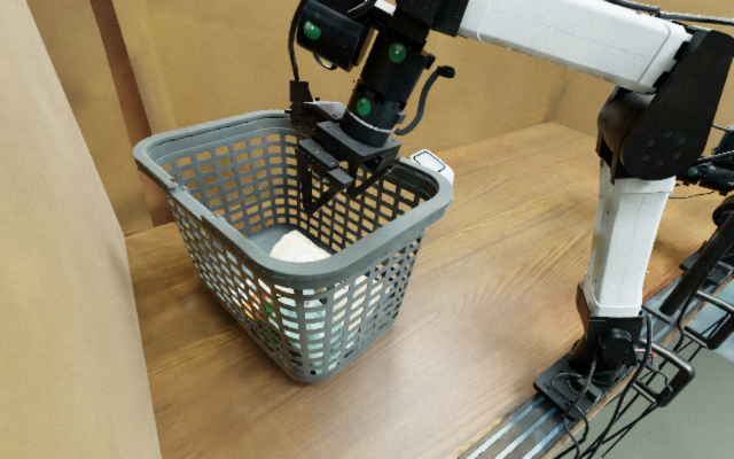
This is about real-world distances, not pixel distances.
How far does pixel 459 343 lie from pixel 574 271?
1.153 feet

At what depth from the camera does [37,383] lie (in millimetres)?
215

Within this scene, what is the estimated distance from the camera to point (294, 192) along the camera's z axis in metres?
1.034

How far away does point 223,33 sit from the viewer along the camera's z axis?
2.470 ft

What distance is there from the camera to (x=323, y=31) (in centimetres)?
35.9

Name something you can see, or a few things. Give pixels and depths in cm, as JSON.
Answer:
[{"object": "grey plastic basket", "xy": [242, 255], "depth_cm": 39.3}]

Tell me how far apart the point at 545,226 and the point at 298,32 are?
0.803m

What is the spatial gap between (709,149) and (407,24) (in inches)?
53.90

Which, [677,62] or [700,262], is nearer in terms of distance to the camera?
[677,62]

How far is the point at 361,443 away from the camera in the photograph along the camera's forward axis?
20.07 inches

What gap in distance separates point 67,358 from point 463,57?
1178 millimetres

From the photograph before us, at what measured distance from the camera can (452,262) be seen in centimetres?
82.5

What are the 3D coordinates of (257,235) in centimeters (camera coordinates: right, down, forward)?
(-23.4, 1.3, 80.7)

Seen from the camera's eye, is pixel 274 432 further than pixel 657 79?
Yes

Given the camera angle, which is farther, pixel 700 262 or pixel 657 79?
pixel 700 262

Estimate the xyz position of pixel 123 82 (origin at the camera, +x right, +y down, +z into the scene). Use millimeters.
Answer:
(-503, -304, 780)

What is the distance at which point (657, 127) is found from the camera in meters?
0.331

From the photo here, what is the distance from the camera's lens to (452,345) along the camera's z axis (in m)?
0.646
